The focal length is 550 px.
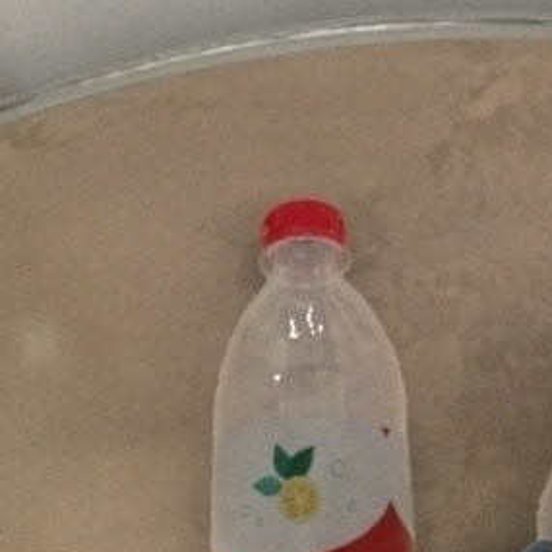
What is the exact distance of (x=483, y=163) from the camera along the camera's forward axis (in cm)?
25.1

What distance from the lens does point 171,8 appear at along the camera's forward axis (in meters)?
0.371

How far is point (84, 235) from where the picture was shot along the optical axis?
0.259 meters

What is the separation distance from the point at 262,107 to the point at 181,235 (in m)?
0.088

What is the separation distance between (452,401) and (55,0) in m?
0.371

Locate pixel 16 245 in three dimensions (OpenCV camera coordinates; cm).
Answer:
(-13.4, -2.0, 26.4)

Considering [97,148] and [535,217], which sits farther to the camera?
[97,148]

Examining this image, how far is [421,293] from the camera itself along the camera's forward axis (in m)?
0.220

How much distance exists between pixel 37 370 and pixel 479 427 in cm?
18.6

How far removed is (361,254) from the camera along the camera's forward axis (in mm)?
232

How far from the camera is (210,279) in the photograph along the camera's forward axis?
236 mm

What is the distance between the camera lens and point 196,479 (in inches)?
7.59

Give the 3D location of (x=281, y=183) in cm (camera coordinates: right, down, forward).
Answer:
(0.3, -4.4, 25.8)

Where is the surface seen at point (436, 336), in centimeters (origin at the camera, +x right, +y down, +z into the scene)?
(6.3, 2.3, 20.9)

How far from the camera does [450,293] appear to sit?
0.218 m

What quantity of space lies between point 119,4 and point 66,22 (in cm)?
4.2

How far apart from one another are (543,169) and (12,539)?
0.293m

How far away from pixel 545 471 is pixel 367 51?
0.242 m

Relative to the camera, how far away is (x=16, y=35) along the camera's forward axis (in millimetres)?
368
